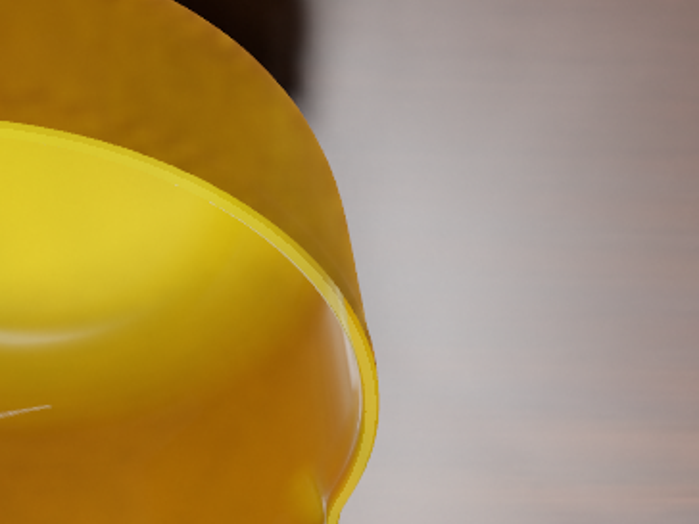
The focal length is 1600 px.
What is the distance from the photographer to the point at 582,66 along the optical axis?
0.501 feet

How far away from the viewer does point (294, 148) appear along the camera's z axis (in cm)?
12.3

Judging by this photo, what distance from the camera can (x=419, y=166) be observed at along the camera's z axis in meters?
0.157

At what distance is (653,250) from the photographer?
0.169m

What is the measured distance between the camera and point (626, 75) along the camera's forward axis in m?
0.154

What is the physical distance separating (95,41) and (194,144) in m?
0.011

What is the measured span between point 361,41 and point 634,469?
0.227ft

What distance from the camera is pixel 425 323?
0.559ft

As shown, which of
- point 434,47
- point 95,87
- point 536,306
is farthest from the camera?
point 536,306

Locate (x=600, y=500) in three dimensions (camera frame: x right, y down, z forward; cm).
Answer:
(3.0, 2.8, 19.2)

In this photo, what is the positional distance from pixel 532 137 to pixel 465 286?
0.063 ft

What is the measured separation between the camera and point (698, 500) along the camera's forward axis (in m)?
0.195

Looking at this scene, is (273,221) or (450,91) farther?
(450,91)

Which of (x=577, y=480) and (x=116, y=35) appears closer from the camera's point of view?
(x=116, y=35)

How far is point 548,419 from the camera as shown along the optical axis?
18.2 cm

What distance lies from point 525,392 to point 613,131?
0.114 ft

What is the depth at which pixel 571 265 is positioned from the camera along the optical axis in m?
0.168

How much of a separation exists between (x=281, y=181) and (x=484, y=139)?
4.4cm

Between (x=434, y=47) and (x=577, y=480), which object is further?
(x=577, y=480)

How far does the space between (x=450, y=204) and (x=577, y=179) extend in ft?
0.042

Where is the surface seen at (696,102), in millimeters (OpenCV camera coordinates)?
(33, -15, 157)

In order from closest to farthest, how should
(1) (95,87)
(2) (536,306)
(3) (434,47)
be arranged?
(1) (95,87) → (3) (434,47) → (2) (536,306)

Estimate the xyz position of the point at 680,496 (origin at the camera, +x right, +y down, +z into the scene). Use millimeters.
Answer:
(39, 28, 194)
